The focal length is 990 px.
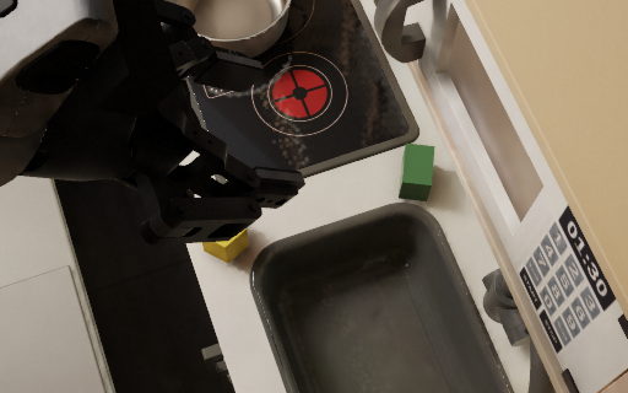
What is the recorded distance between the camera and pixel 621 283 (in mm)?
457

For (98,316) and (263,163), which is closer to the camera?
(263,163)

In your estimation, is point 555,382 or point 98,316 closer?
point 555,382

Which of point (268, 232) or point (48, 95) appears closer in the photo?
point (48, 95)

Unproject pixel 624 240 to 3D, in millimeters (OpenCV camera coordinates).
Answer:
(146, 20, 465)

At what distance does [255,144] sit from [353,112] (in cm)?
9.8

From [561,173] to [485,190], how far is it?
0.426 ft

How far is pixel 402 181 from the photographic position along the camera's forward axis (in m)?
0.877

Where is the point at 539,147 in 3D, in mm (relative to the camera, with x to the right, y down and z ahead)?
(114, -25, 505)

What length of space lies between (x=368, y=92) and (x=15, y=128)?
1.939 feet

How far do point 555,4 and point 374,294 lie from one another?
1.530ft

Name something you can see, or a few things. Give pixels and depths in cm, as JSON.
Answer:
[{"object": "green block", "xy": [411, 184], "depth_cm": 87.9}]

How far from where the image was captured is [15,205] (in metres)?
1.032

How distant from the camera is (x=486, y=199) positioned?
611 millimetres

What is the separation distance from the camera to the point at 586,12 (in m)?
0.516

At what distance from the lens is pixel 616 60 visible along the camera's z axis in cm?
50.4

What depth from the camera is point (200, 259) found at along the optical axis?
0.882 meters

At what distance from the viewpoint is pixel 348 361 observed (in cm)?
91.0
